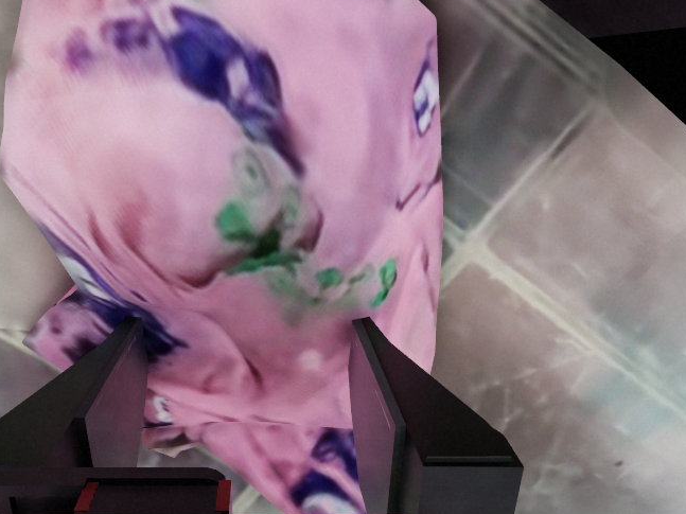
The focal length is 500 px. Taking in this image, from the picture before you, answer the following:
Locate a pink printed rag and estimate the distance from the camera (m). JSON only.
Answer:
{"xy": [226, 101], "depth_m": 0.138}

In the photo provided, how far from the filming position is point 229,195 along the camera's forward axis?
5.56 inches

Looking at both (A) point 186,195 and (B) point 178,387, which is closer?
(A) point 186,195

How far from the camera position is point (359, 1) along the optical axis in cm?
15.5

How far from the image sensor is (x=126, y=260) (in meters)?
0.15

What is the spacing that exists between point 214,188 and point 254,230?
0.057ft

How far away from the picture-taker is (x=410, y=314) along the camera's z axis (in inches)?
7.89

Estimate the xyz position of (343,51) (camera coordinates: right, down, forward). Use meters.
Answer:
(0.000, -0.063, 0.152)

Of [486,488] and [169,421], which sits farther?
[169,421]

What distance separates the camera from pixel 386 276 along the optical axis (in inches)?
6.93

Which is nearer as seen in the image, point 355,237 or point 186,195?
point 186,195

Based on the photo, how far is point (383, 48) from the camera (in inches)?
6.29

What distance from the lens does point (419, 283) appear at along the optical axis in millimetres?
198

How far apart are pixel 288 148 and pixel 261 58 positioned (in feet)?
0.09

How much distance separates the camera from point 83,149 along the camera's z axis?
0.452 ft

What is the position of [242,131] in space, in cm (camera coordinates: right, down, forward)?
(-2.9, -3.6, 14.0)

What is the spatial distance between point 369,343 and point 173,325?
0.217 ft

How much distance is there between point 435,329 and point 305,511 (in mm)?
89
